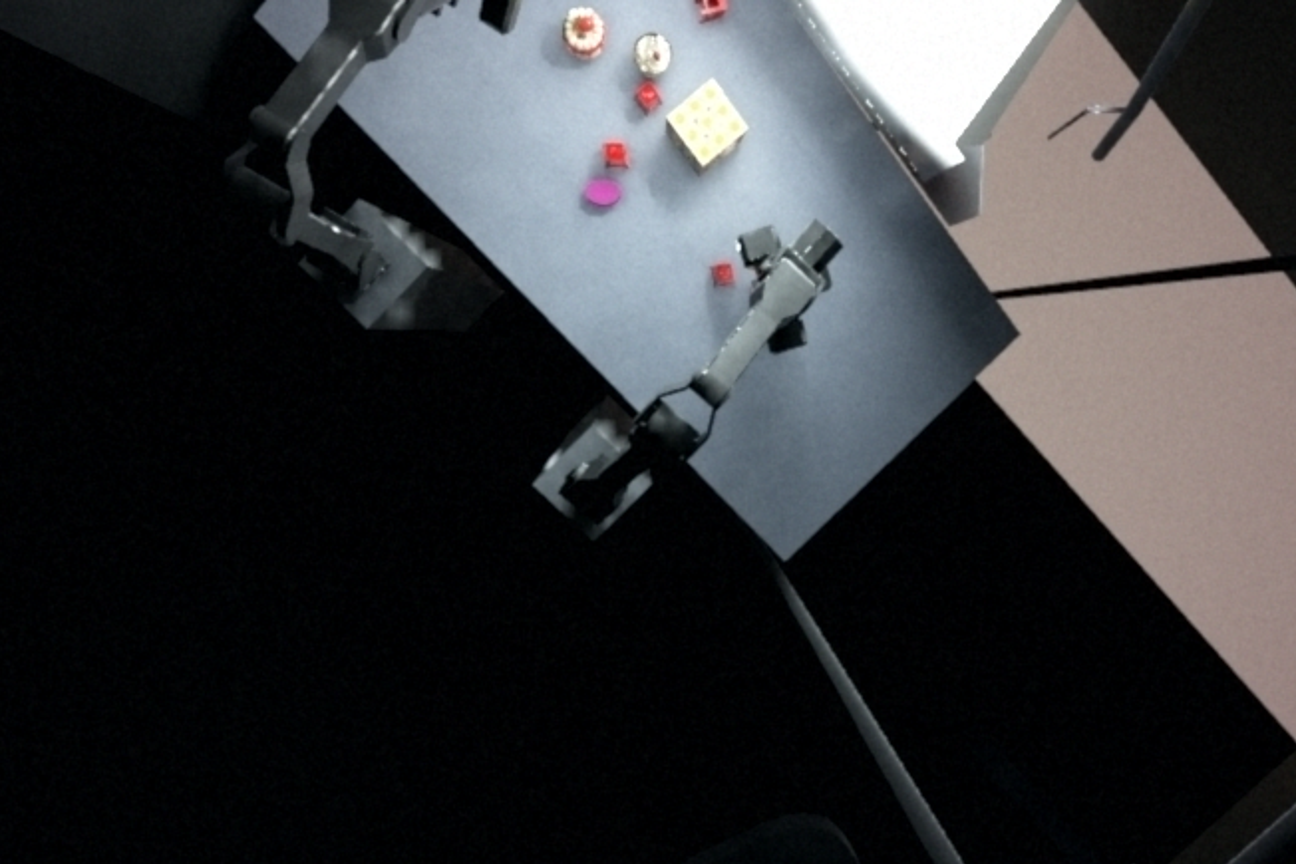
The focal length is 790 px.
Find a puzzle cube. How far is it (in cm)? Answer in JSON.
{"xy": [700, 140], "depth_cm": 117.5}
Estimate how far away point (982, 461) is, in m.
2.175
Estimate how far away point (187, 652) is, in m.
2.085
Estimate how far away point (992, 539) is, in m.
2.217
